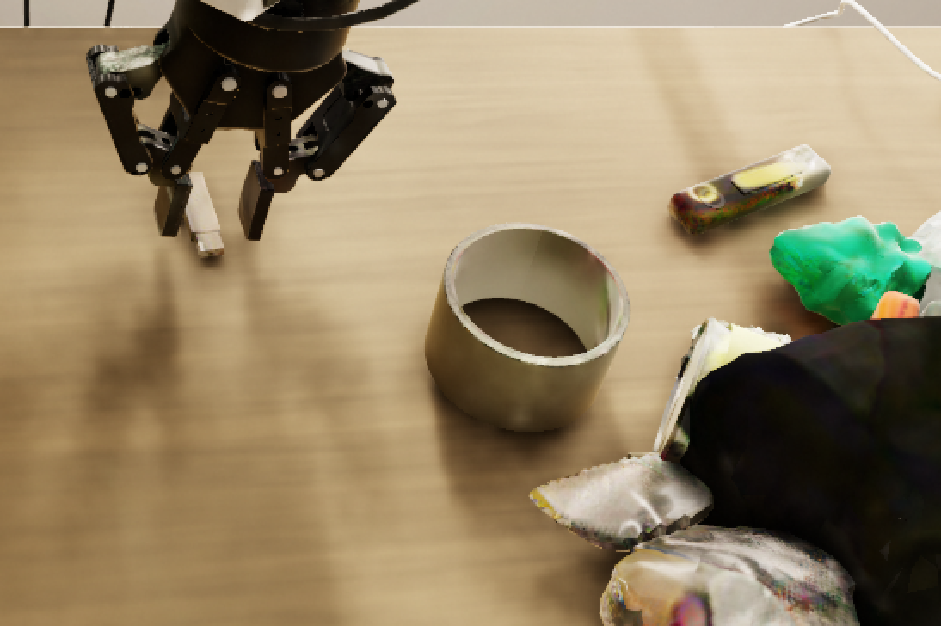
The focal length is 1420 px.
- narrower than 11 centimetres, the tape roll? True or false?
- true
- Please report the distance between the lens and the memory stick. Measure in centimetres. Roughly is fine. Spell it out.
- sixty-nine centimetres
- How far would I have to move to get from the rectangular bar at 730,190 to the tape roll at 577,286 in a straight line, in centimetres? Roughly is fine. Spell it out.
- thirteen centimetres
